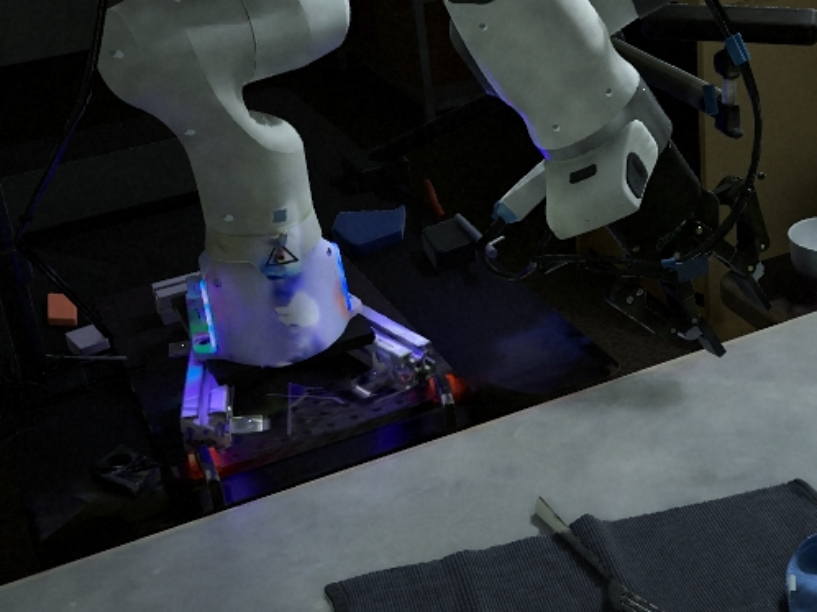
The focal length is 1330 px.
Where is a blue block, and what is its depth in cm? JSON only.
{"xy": [363, 237], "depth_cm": 171.9}
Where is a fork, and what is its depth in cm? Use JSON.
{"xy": [617, 593], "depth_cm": 102.9}
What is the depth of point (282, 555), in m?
1.138
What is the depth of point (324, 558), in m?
1.129
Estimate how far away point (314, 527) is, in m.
1.170
